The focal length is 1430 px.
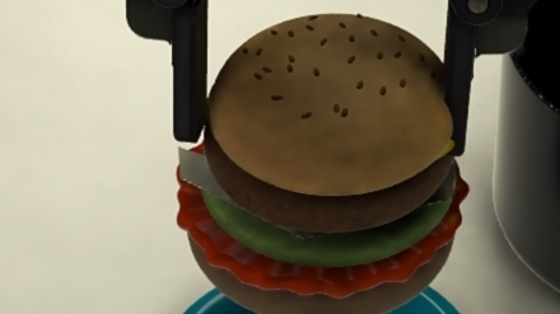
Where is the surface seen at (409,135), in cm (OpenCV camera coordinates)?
(3.2, -0.5, 35.9)

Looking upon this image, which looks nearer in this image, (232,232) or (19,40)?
(232,232)

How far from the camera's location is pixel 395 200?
0.366m

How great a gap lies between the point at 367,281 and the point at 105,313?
0.135 metres

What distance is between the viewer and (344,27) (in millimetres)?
382

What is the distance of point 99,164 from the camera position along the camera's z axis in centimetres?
53.9

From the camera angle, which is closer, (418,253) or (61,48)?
(418,253)

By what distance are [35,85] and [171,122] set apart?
0.062 m

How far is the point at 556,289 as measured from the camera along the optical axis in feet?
1.583

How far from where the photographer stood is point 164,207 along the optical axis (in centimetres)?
52.1

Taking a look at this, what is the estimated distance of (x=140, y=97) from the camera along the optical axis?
57.0cm

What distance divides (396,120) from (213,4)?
0.887ft

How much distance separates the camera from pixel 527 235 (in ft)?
1.576

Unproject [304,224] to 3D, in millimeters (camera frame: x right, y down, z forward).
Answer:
(6, 17, 366)

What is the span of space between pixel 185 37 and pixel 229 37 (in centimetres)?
23.1

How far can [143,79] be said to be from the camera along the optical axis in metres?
0.578

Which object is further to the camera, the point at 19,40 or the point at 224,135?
the point at 19,40
